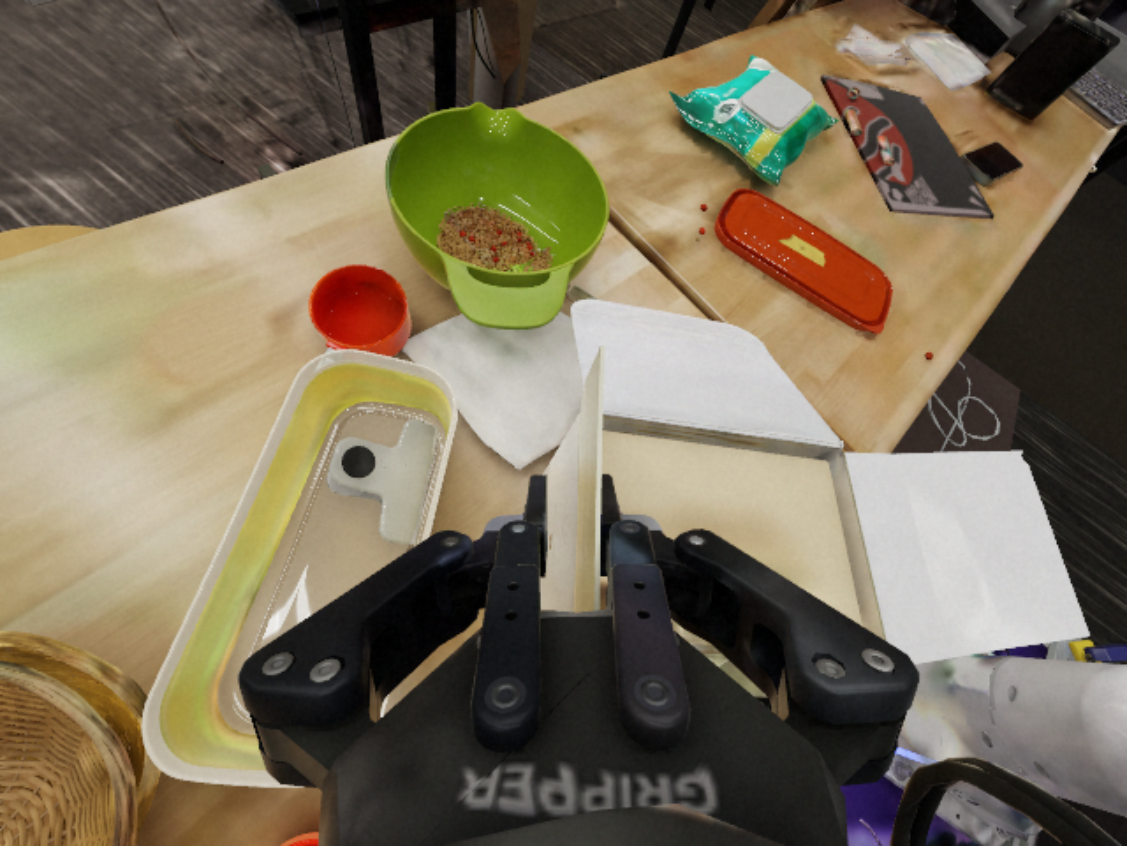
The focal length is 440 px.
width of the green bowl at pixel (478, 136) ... 18cm.
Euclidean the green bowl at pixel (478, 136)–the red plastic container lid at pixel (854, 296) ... 46cm.
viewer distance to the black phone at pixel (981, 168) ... 75cm.
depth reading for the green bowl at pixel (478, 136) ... 42cm.
